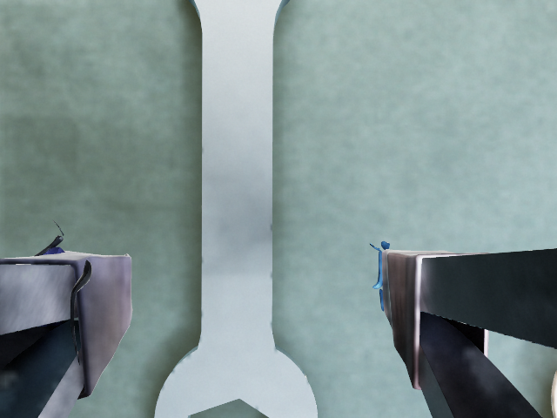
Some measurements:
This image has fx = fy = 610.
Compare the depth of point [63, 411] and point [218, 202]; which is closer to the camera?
point [63, 411]
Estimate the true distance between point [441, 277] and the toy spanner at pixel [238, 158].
82 millimeters
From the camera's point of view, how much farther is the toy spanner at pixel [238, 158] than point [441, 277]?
69 millimeters
